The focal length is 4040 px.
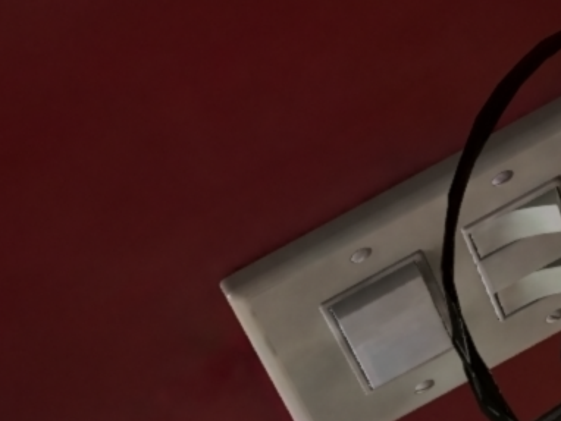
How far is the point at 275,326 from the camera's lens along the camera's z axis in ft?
3.774

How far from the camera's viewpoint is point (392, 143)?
111.3 cm

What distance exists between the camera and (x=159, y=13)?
1.011 meters

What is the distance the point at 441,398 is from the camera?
49.32 inches

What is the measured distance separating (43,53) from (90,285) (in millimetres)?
117

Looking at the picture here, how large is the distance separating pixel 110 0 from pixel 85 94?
37mm

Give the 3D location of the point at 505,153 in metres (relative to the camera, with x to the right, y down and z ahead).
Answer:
(0.063, -0.016, 1.130)

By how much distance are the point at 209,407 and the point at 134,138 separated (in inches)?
6.24

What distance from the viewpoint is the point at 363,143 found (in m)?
1.106

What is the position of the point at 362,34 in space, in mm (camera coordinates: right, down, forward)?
(21, -46, 1060)

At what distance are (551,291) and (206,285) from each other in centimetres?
12.6

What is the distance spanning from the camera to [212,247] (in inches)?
43.93

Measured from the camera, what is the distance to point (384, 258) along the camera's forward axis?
1147mm

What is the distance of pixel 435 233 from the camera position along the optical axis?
1148mm

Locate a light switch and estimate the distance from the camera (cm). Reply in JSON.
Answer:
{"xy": [526, 291], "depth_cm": 120.1}
